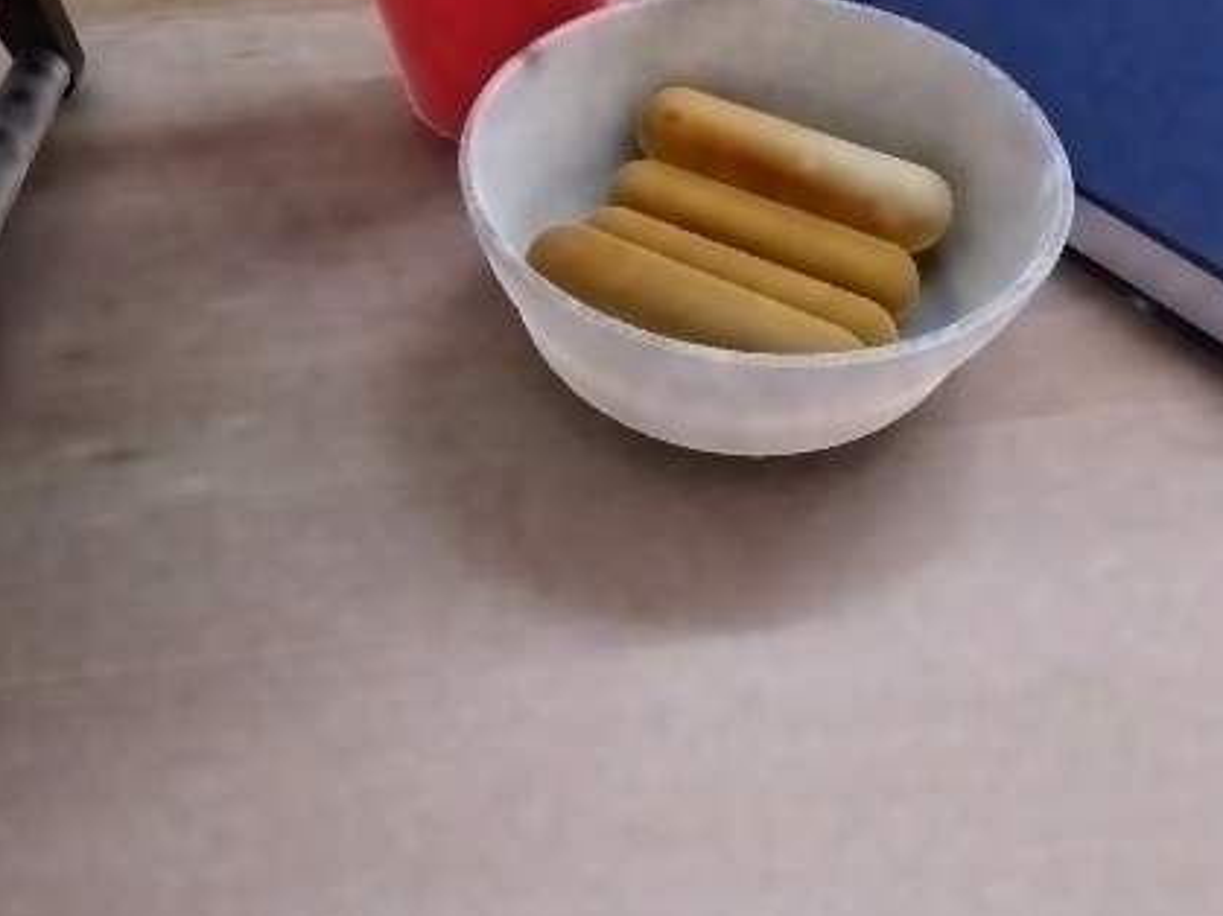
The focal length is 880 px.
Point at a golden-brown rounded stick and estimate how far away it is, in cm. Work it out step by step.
Location: (795, 173)
Endpoints: (642, 109), (948, 222)
Apparent size = sqrt((948 - 642)**2 + (222 - 109)**2) = 326 px
Real size ~ 7.2 cm
Distance = focal length * real size / apparent size = 880 * 7.2 / 326 = 19.4 cm
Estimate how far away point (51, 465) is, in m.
0.183
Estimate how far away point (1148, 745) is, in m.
0.144
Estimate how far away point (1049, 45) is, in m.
0.239
